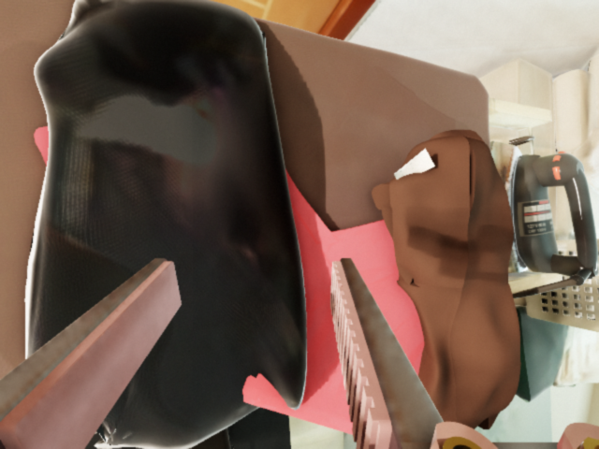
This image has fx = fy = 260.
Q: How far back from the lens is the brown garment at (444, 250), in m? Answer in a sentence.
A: In camera coordinates, the brown garment at (444, 250) has a depth of 0.25 metres.
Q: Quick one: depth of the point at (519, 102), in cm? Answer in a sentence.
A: The camera is separated from the point at (519, 102) by 98 centimetres.
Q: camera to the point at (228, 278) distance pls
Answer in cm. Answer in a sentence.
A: The distance from the camera to the point at (228, 278) is 21 centimetres.
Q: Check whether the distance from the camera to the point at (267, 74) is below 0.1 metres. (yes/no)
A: no
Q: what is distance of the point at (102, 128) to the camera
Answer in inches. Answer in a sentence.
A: The depth of the point at (102, 128) is 7 inches.
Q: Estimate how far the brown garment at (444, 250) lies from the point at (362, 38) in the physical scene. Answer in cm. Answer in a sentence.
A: Going straight from the point at (362, 38) to the brown garment at (444, 250) covers 106 centimetres.
